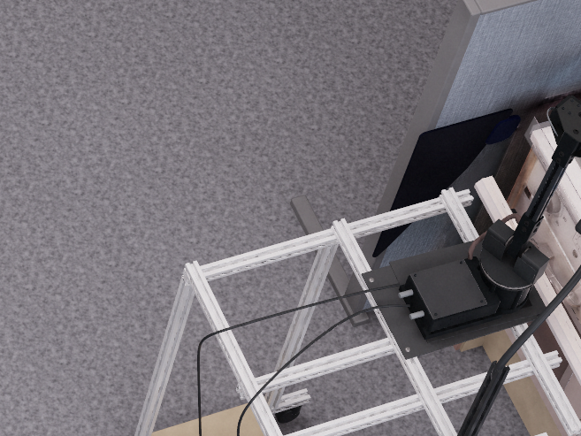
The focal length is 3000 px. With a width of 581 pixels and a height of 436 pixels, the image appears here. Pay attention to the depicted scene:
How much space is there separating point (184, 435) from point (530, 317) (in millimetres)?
722

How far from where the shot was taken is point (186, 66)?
5.62 meters

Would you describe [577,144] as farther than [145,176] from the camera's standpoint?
No

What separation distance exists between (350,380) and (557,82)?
70.5 centimetres

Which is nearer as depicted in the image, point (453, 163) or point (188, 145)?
point (453, 163)

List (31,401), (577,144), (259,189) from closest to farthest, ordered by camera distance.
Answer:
(577,144) < (31,401) < (259,189)

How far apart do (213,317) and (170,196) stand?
914 millimetres

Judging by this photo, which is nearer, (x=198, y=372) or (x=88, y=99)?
(x=198, y=372)

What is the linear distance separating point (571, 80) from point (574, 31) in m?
0.16

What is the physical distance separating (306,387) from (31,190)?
0.62 m

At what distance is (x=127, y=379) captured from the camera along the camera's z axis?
522.2 centimetres

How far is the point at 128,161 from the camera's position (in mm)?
5475

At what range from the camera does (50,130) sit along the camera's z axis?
5480mm

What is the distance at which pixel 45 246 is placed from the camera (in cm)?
534.1

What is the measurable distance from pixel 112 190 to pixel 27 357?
0.39 metres

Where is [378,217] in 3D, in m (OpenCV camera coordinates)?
(0.140, -0.001, 4.746)

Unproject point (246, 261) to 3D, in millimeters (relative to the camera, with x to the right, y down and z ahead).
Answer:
(-69, 67, 4653)

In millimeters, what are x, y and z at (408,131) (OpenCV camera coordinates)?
(195, -143, 4953)

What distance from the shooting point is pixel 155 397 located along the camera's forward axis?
16.118ft

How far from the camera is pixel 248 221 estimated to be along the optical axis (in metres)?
5.45

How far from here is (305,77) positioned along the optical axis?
5656 millimetres

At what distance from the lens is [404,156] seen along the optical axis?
16.383ft

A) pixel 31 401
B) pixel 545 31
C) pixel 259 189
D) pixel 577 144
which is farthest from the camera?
pixel 259 189
